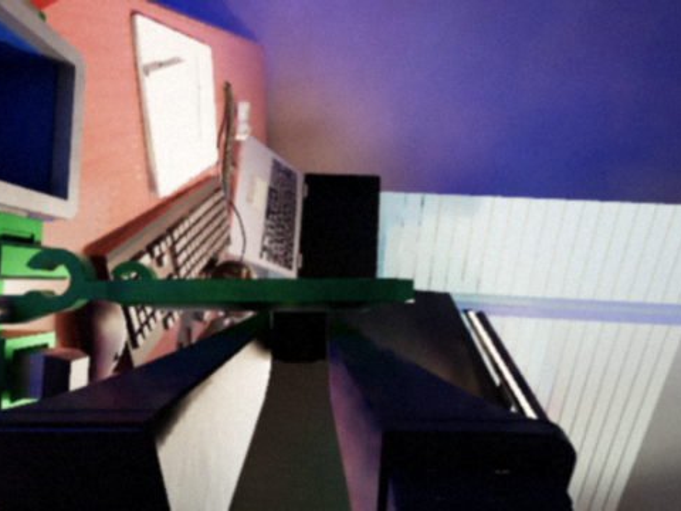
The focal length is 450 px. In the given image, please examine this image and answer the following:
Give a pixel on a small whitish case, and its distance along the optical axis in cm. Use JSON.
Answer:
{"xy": [240, 132], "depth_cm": 99.1}

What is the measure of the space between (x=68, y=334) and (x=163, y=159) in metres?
0.272

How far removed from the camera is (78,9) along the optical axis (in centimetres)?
41.5

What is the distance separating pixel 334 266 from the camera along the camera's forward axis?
1122 mm

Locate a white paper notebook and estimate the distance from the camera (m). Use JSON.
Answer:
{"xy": [176, 136], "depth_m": 0.643}

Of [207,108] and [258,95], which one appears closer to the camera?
[207,108]

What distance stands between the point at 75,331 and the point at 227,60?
707 mm

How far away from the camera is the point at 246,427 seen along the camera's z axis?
107 mm

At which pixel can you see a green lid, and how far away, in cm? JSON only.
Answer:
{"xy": [297, 315], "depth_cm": 12.7}

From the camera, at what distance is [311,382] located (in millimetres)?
765

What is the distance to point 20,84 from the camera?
0.172 m

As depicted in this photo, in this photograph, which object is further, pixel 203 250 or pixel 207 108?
pixel 207 108

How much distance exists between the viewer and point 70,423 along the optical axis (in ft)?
0.200

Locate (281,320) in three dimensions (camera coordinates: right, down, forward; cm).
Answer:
(-1.7, 1.9, 12.8)

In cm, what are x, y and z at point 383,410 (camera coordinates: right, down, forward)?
(0.6, 2.4, 6.8)

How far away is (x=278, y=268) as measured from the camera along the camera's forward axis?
1.058m

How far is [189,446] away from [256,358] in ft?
0.119

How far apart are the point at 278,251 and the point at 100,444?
1.011 meters

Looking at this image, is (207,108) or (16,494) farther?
(207,108)

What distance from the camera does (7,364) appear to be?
0.438 ft
